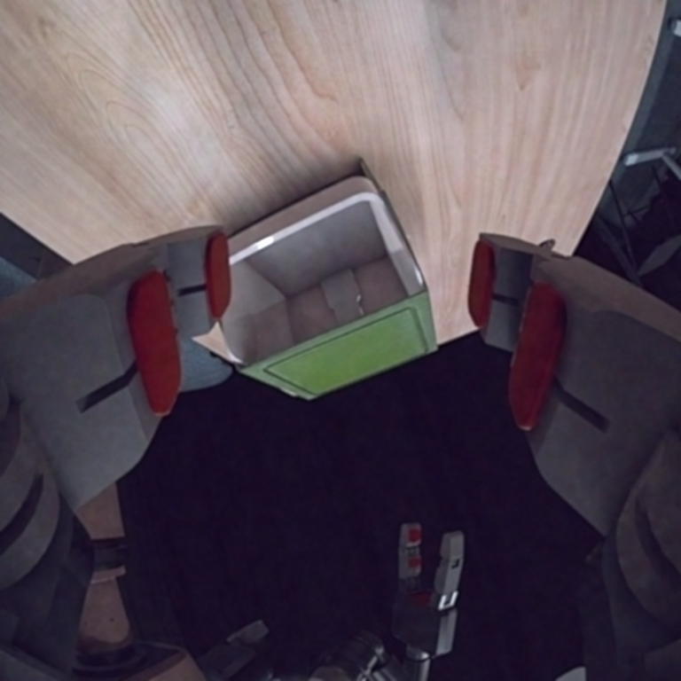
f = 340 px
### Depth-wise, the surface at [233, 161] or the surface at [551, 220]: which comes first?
The surface at [233, 161].

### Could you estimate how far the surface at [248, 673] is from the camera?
16.2 inches.

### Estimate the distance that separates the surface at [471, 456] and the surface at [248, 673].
47.4 inches.

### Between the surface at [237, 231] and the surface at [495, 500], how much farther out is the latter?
38.1 inches.

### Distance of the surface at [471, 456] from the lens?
53.3 inches.

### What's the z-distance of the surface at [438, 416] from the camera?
59.0 inches.

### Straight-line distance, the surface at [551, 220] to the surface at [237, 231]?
15.9 inches.

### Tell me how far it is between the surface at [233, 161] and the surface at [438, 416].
57.7 inches.

